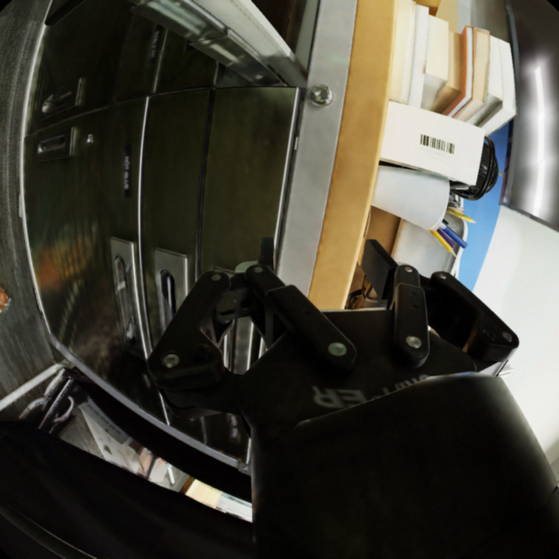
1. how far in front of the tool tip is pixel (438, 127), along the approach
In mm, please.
133 millimeters or so.
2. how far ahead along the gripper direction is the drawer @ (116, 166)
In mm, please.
172 millimeters more.
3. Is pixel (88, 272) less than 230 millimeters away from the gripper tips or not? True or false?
false
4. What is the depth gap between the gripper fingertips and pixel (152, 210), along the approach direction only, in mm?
That'd be 139 millimeters.
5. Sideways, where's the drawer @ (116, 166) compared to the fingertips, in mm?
Around 230 millimeters to the left.
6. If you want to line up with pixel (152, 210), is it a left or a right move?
Easy: left.
